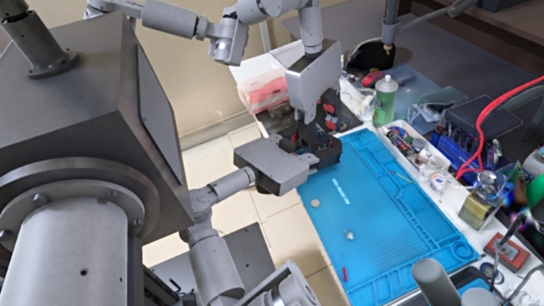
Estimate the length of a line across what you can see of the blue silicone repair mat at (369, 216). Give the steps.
Actual size ≈ 31.3 cm
Endpoints: (321, 241), (422, 190)
Size in pixels = sqrt((422 - 321)^2 + (241 - 190)^2) = 113 px
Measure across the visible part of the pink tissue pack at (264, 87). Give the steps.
Actual size ≈ 13.0 cm
Endpoints: (259, 75), (272, 106)
Size in pixels = sqrt((272 - 259)^2 + (106 - 75)^2) = 34 px
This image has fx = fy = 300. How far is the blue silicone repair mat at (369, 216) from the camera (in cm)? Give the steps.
Depth = focal length * actual size / size in pixels = 300 * 31.3 / 113 = 83.1 cm
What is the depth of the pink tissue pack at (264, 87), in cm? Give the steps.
Depth = focal length * actual size / size in pixels = 300 * 13.0 / 34 = 114.7 cm
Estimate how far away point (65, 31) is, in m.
0.487
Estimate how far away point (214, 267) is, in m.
0.511
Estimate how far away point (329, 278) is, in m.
1.470
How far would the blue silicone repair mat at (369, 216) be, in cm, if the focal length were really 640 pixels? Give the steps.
Depth = focal length * actual size / size in pixels = 640 * 31.3 / 113 = 177.3 cm
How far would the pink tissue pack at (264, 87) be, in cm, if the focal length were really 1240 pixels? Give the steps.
Depth = focal length * actual size / size in pixels = 1240 * 13.0 / 34 = 474.1 cm
